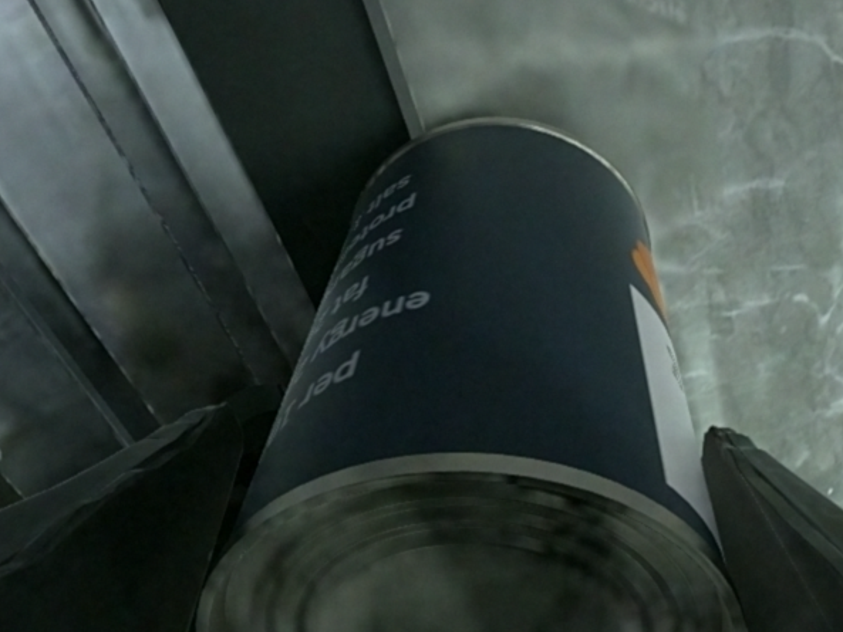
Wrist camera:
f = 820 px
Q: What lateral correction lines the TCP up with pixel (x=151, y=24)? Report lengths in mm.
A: 57mm to the left
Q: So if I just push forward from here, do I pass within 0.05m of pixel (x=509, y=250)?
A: Yes
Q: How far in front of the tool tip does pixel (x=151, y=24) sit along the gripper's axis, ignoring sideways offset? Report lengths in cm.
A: 5.5cm
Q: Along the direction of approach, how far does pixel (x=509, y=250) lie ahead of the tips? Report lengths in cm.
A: 1.6cm
